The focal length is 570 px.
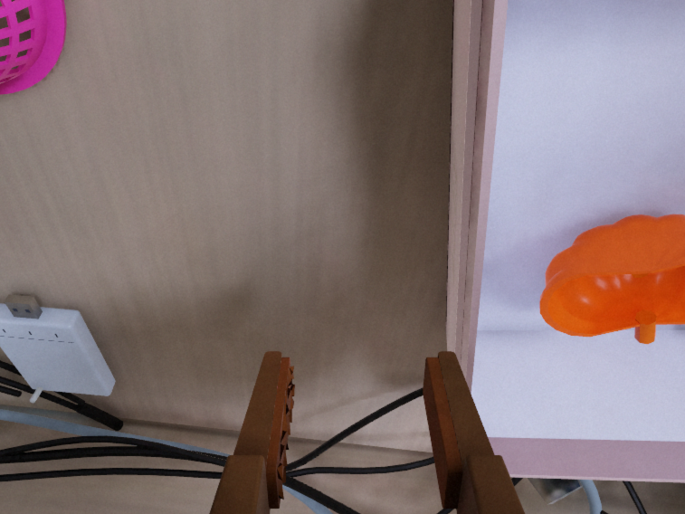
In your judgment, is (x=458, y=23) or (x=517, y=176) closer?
(x=458, y=23)

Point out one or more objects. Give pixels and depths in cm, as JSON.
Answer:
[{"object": "pink toy strainer", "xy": [42, 14], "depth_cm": 16.2}, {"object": "orange plastic toy", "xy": [640, 292], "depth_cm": 21.1}, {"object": "small white box", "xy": [33, 345], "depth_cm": 28.8}]

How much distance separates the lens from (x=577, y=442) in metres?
0.223

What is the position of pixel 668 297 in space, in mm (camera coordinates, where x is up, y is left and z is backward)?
(-15, -118, -207)

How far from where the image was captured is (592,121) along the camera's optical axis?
17.5cm

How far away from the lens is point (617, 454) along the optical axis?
0.218 m

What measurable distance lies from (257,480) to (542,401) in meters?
0.164

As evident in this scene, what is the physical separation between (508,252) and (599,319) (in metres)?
0.041

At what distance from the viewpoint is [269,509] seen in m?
0.117

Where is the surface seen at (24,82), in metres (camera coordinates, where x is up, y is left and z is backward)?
(0.055, 0.101, -0.182)

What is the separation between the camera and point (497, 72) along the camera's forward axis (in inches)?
3.67

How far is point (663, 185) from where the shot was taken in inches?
7.51

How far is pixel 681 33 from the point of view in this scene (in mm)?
152

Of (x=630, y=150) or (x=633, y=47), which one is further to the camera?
(x=630, y=150)

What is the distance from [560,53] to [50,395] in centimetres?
33.0

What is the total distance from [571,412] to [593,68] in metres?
0.137

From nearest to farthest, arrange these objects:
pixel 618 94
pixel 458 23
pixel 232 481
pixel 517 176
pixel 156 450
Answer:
pixel 232 481
pixel 458 23
pixel 618 94
pixel 517 176
pixel 156 450

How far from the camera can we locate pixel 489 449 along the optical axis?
0.116 meters
